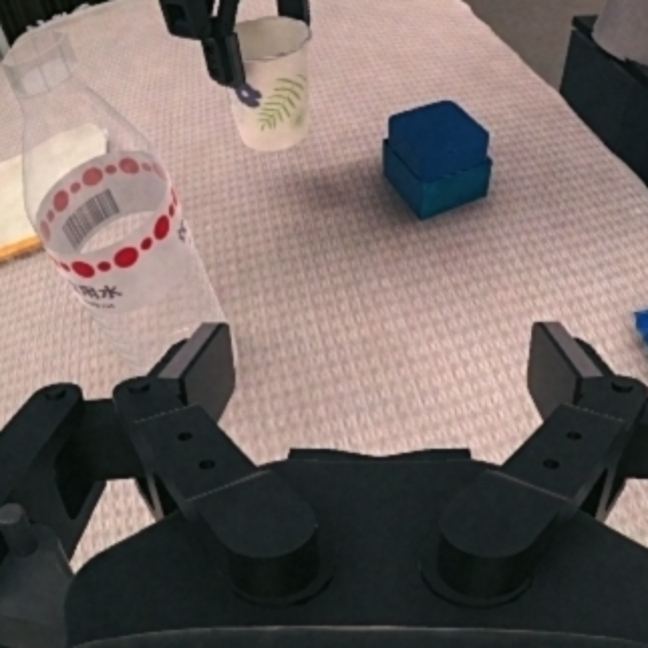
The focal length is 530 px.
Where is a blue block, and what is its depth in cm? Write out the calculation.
Pixel: (439, 182)
Edge pixels: (417, 106), (456, 207)
Size in the image = √((456 − 417)² + (207 − 106)²) = 108 px
True size ≈ 8.3 cm
Depth = focal length × true size ÷ size in the image = 530 × 8.3 ÷ 108 = 40.7 cm
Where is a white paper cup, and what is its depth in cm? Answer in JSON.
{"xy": [280, 61], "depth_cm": 31.4}
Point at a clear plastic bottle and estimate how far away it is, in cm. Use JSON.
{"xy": [107, 248], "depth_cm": 19.0}
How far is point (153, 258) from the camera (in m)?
0.209
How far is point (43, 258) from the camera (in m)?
0.387
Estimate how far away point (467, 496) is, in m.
0.061
